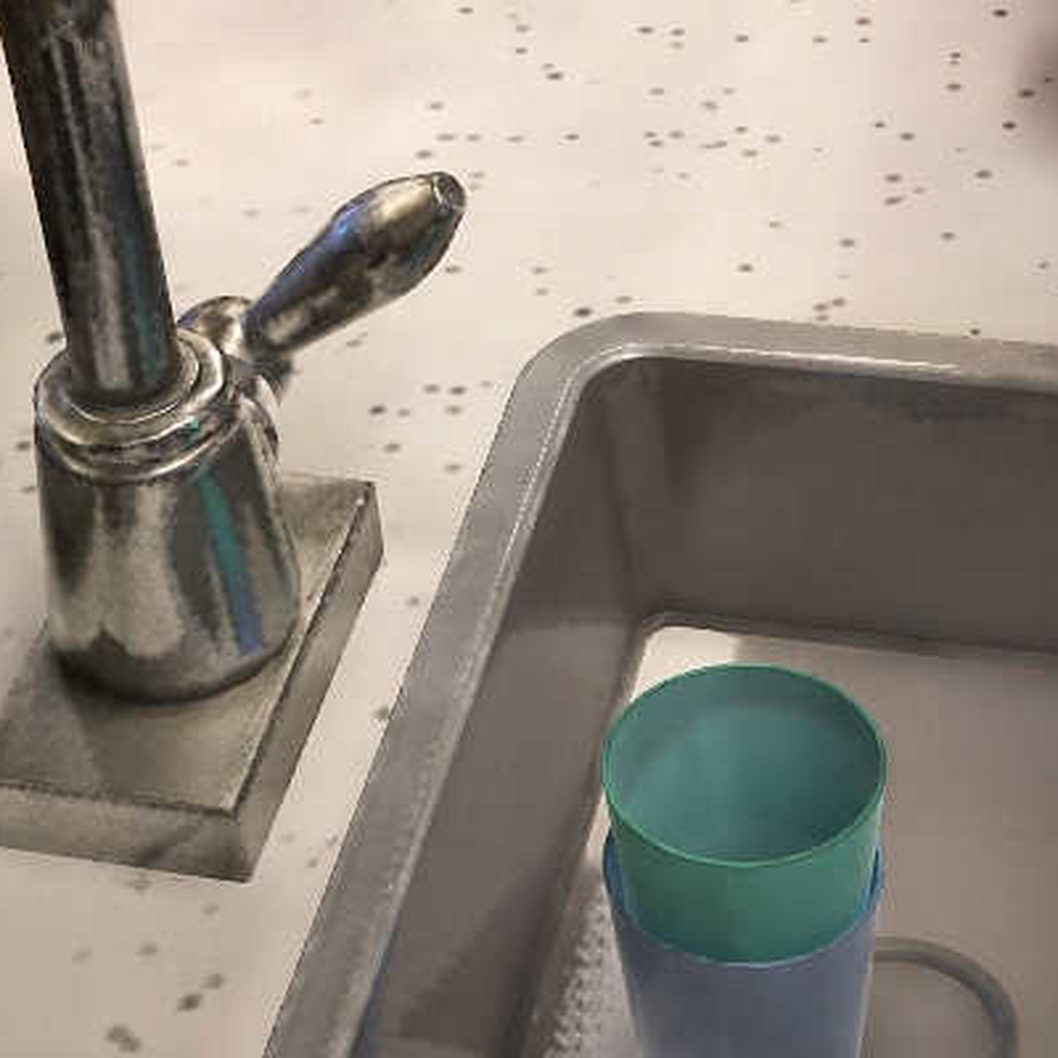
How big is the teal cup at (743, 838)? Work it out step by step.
Physical size ≈ 5.3 cm
Edges: (743, 664), (743, 962)
Size in the image = 962 - 664 = 298 px
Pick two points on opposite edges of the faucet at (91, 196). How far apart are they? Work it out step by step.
Physical size ≈ 1.9 cm
Edges: (37, 208), (150, 184)
Size in the image = sqrt((150 - 37)^2 + (208 - 184)^2) = 116 px
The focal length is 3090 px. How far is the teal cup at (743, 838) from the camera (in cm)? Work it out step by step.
Distance from the camera = focal length * physical size / size in the image = 3090 * 5.3 / 298 = 55.0 cm
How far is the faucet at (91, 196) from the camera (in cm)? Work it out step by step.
Distance from the camera = focal length * physical size / size in the image = 3090 * 1.9 / 116 = 50.6 cm
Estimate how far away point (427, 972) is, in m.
0.549
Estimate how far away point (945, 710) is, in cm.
64.9
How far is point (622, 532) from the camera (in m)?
0.662
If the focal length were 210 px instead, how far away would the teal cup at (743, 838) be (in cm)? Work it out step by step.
Distance from the camera = focal length * physical size / size in the image = 210 * 5.3 / 298 = 3.7 cm
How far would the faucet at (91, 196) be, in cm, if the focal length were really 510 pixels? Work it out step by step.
Distance from the camera = focal length * physical size / size in the image = 510 * 1.9 / 116 = 8.4 cm
